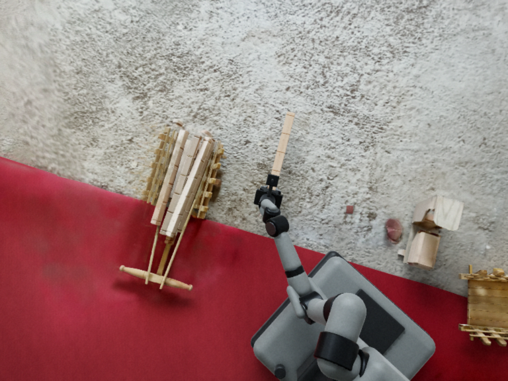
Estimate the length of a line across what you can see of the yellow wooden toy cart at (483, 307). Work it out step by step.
Actual span ~ 25.6 cm
Opposite edges: (483, 269), (483, 343)
Span in pixels = 343 - 269 = 74 px
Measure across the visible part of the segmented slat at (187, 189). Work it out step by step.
Actual span ~ 42.6 cm
Opposite edges: (169, 236), (209, 137)
Span in pixels = sqrt((209 - 169)**2 + (236 - 137)**2) = 107 px
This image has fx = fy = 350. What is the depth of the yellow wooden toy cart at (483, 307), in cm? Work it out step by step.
Depth = focal length * actual span / span in pixels = 350 * 25.6 / 74 = 121.1 cm
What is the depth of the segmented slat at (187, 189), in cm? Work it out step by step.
Depth = focal length * actual span / span in pixels = 350 * 42.6 / 107 = 139.3 cm
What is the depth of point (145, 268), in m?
1.47
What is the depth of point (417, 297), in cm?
138.6
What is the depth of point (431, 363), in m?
1.36
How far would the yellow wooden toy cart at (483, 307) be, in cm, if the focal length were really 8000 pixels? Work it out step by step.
Depth = focal length * actual span / span in pixels = 8000 * 25.6 / 74 = 2767.6 cm
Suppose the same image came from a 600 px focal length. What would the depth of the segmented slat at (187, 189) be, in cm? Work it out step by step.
Depth = focal length * actual span / span in pixels = 600 * 42.6 / 107 = 238.9 cm
